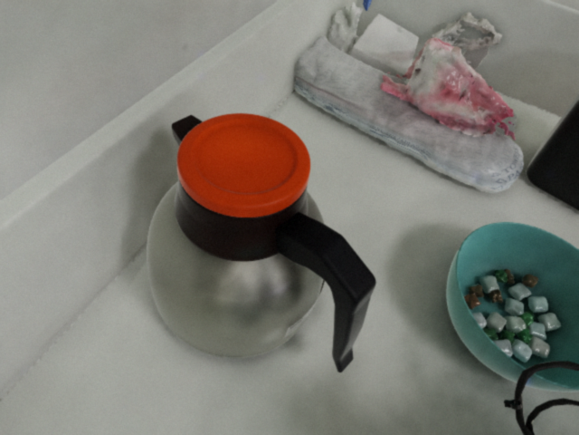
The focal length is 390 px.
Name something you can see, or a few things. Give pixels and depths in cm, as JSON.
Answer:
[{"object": "carafe", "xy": [239, 278], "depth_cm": 27.8}, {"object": "sweet", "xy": [530, 281], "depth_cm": 42.9}, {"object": "crumpled plastic bag", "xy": [438, 67], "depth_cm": 49.2}]

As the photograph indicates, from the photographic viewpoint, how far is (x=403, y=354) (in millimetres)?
383

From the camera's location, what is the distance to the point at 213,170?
0.25 meters

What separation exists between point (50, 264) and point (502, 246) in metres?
0.45

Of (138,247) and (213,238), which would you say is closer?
(213,238)

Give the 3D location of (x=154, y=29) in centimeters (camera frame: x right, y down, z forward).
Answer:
(-10.6, -14.7, 30.5)

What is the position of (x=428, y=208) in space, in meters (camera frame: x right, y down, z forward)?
(0.180, -0.011, 0.505)

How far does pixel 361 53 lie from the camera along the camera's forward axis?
0.63m

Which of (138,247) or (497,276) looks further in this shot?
(497,276)

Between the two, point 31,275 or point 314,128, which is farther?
point 314,128

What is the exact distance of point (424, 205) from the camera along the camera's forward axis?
50.8 centimetres

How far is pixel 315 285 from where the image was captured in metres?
0.32

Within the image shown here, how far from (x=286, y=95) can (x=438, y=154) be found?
241mm

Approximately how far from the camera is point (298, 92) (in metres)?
0.61

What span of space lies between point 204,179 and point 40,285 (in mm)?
165

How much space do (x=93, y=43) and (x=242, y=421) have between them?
311 mm

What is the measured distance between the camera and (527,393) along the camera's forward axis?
37.7 cm

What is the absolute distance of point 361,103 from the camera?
54.8 centimetres
